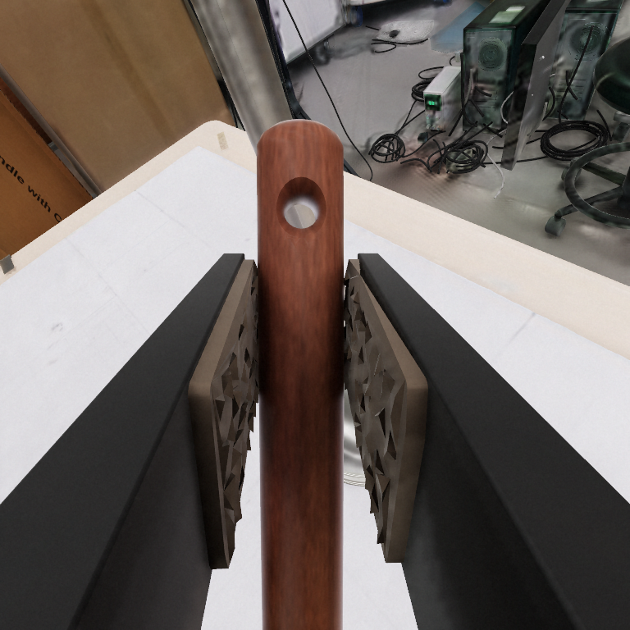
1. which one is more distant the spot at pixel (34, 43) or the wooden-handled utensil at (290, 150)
The spot at pixel (34, 43).
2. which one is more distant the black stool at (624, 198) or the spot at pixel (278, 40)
The spot at pixel (278, 40).
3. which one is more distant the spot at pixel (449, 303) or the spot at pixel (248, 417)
The spot at pixel (449, 303).
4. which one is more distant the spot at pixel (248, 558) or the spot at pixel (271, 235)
The spot at pixel (248, 558).
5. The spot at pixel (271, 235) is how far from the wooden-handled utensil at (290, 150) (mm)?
15 mm.
